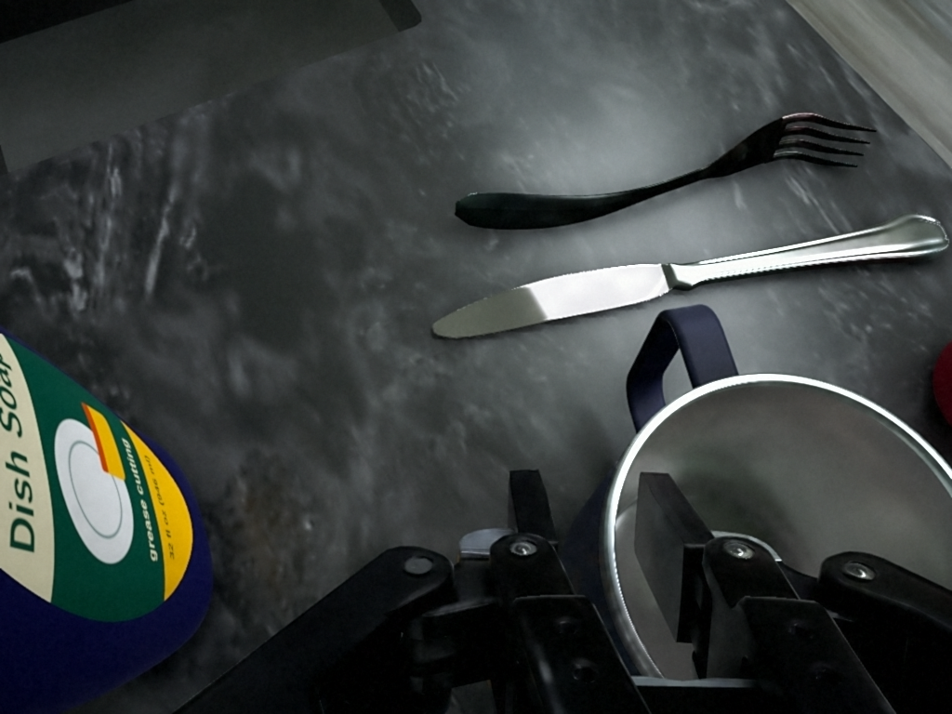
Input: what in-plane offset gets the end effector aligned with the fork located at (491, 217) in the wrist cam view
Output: 19 millimeters left and 66 millimeters up
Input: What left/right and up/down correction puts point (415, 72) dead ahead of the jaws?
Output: 56 millimeters left and 136 millimeters up
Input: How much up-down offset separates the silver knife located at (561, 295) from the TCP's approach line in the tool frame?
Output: 34 millimeters up
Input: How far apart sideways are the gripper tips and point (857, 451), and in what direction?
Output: 75 millimeters right
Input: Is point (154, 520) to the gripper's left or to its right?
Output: left
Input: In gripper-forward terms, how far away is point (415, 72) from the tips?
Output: 216 millimeters
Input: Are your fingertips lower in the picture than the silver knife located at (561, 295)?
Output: yes
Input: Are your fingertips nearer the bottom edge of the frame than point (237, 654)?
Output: no
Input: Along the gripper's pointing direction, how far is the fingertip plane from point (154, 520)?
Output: 37 millimeters
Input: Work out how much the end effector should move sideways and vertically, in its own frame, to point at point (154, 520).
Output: 124 millimeters left and 21 millimeters down
